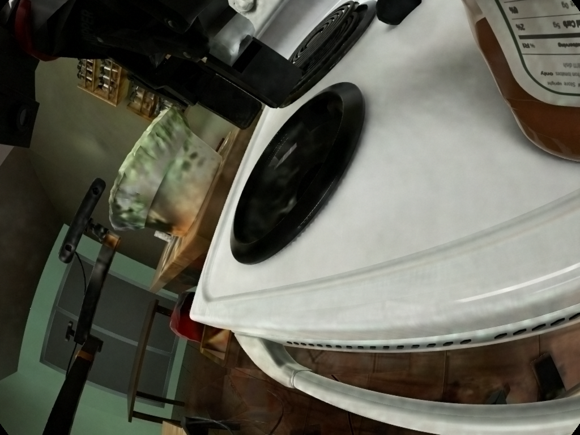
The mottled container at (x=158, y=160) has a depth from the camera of 19.3 inches.
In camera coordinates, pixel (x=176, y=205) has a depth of 21.0 inches.
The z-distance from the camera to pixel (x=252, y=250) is 7.1 inches.
